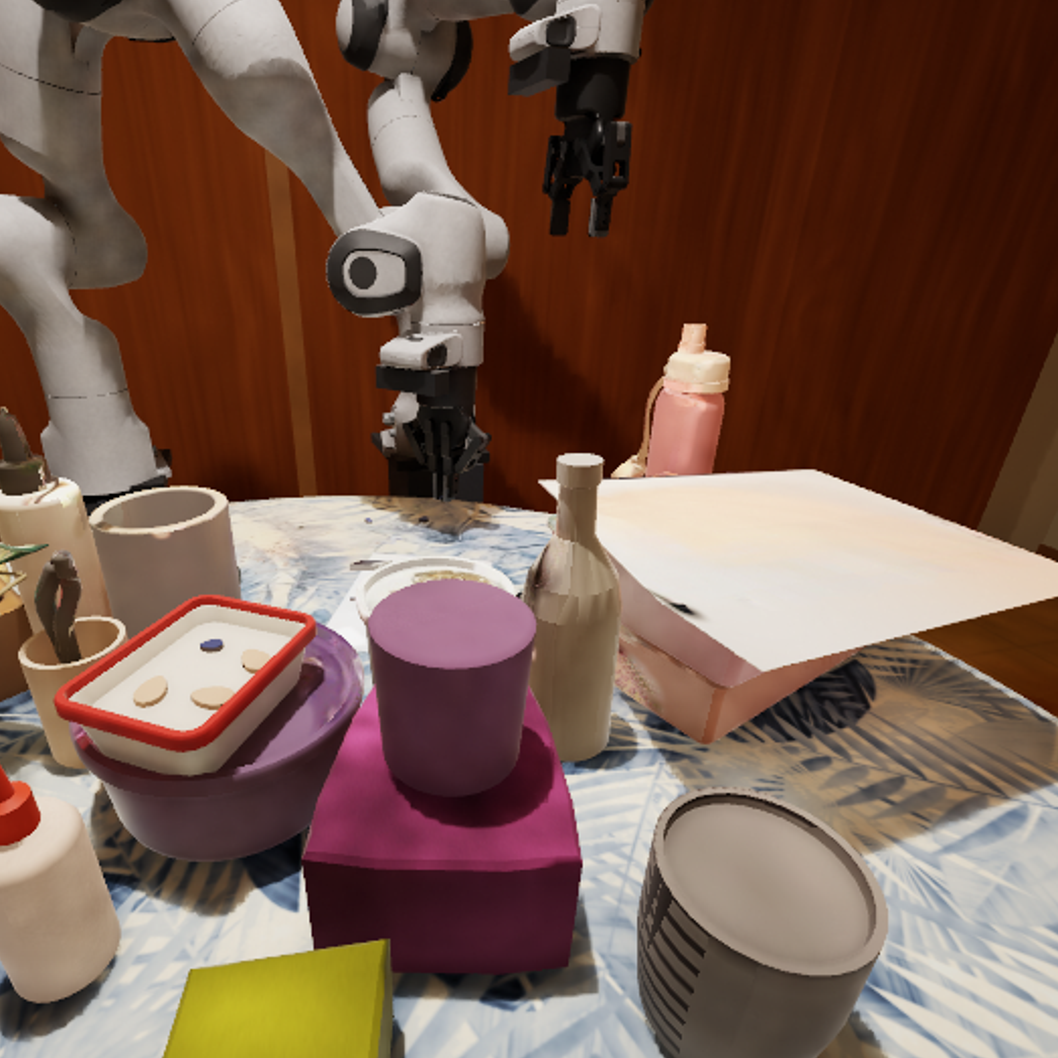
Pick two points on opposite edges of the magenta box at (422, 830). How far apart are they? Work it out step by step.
True size ≈ 13.0 cm
Edge pixels: (309, 830), (578, 830)
Apparent size = 578 − 309 = 269 px
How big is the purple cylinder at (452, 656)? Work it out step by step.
True size ≈ 11.1 cm
Edge pixels: (452, 579), (452, 797)
Apparent size = 797 − 579 = 218 px
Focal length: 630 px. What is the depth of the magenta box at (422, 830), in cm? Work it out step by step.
Distance from the camera = focal length × true size / apparent size = 630 × 13.0 / 269 = 30.4 cm
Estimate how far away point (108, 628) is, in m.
0.463
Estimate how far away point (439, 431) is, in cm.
78.9
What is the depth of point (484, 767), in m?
0.311
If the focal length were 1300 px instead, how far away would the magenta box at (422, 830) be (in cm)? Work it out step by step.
Distance from the camera = focal length × true size / apparent size = 1300 × 13.0 / 269 = 62.8 cm
